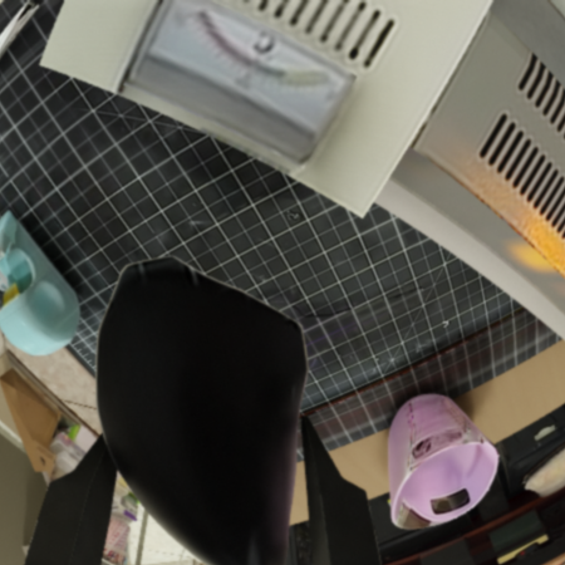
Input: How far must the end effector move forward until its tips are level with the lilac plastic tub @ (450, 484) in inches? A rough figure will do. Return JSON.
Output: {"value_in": 4}
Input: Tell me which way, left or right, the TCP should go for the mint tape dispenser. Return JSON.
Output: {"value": "left"}
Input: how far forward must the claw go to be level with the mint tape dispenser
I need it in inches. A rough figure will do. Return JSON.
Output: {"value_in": 5}
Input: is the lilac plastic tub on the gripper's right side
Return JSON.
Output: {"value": true}
